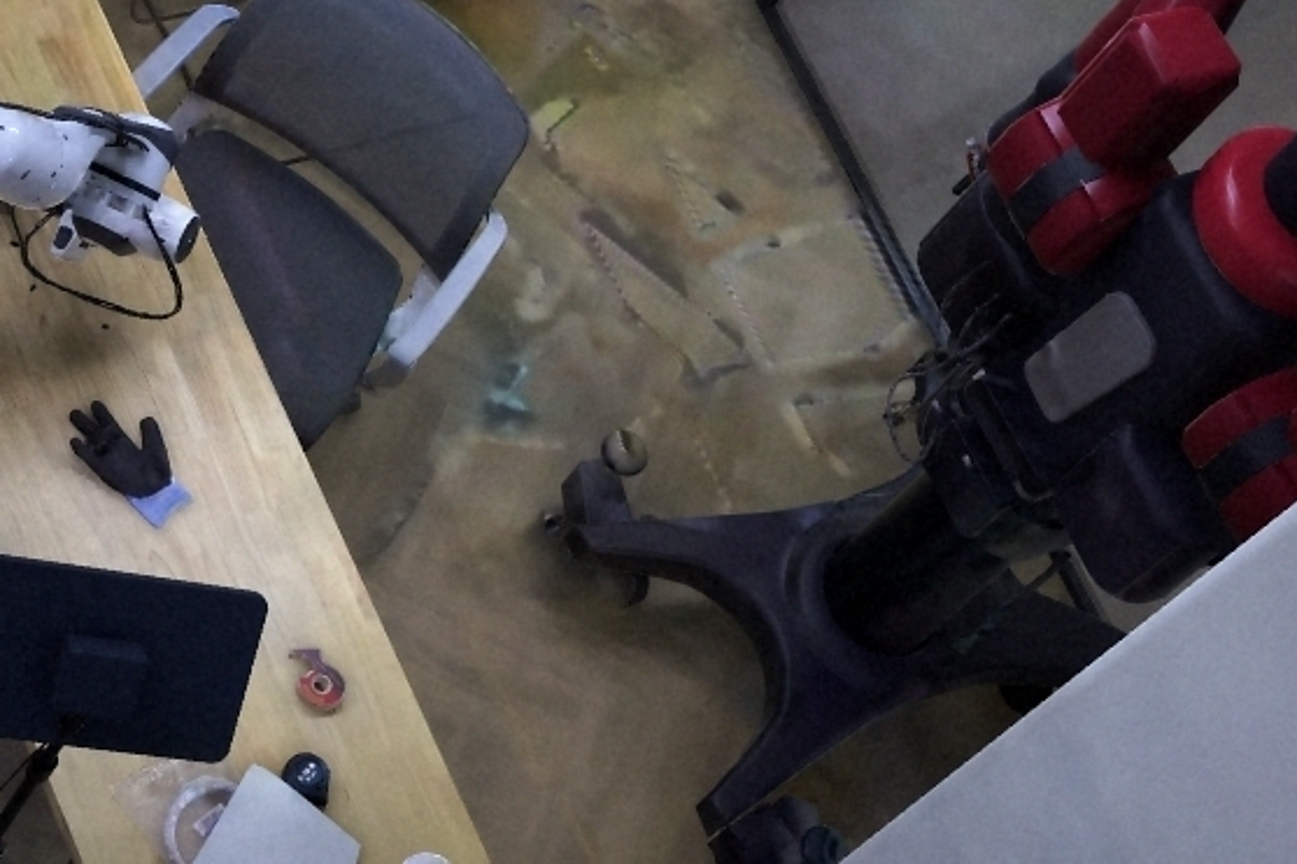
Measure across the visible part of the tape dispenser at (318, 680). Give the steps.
Actual span ≈ 8.8 cm
Opposite edges: (314, 647), (323, 710)
Span in the image = sqrt((323 - 314)^2 + (710 - 647)^2) = 64 px
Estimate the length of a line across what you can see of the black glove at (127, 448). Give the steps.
Actual span ≈ 17.2 cm
Opposite edges: (93, 414), (183, 504)
Span in the image = sqrt((183 - 93)^2 + (504 - 414)^2) = 127 px
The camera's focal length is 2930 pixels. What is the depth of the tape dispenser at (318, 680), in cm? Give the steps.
Distance from the camera = focal length * actual span / span in the image = 2930 * 8.8 / 64 = 402.9 cm
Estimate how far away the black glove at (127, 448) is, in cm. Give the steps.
Distance from the camera = focal length * actual span / span in the image = 2930 * 17.2 / 127 = 396.8 cm
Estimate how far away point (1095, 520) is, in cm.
416.4
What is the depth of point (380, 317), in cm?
452.0
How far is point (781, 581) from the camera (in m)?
4.847
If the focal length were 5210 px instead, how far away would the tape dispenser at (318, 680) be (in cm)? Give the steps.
Distance from the camera = focal length * actual span / span in the image = 5210 * 8.8 / 64 = 716.4 cm
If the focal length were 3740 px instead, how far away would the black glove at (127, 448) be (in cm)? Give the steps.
Distance from the camera = focal length * actual span / span in the image = 3740 * 17.2 / 127 = 506.5 cm
